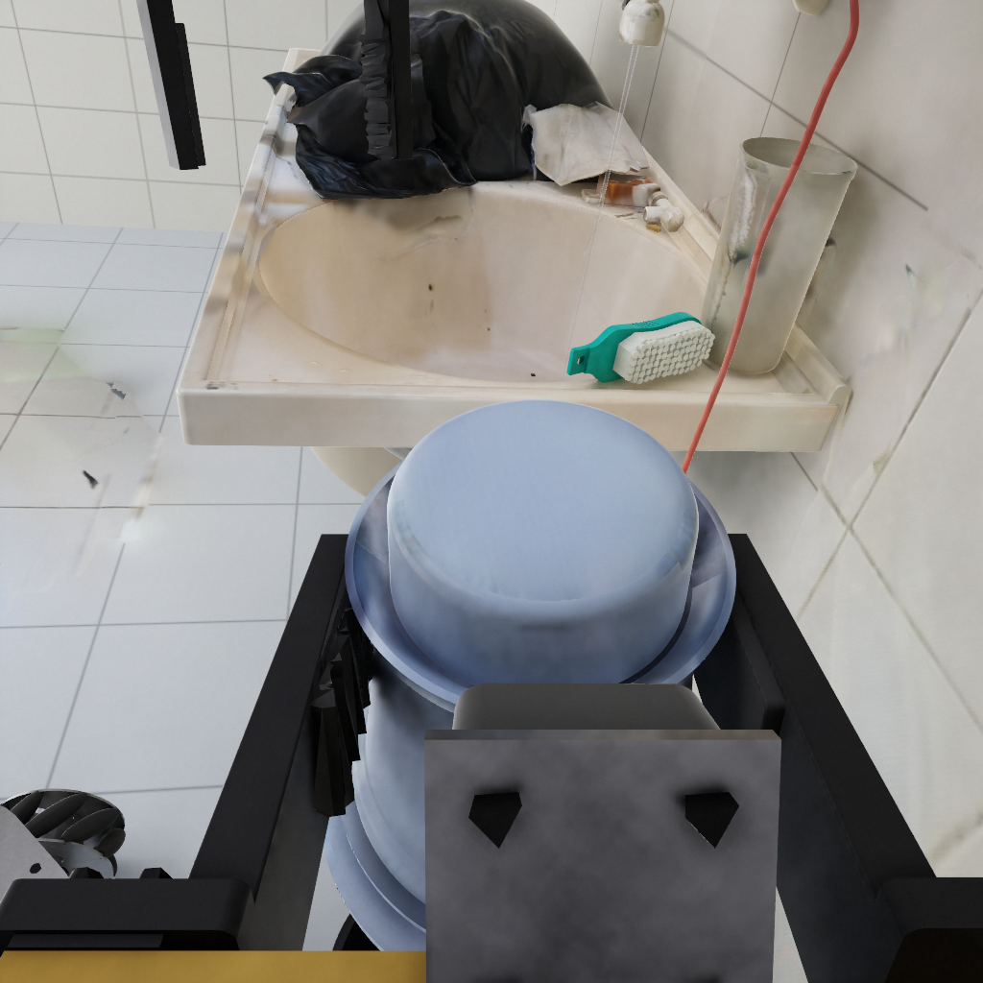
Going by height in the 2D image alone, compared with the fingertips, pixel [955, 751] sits lower.
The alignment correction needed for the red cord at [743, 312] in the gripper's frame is 14.5 centimeters right and 5.1 centimeters down.
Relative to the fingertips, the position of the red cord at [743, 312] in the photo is higher.
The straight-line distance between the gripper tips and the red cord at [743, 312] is 38.2 centimeters.
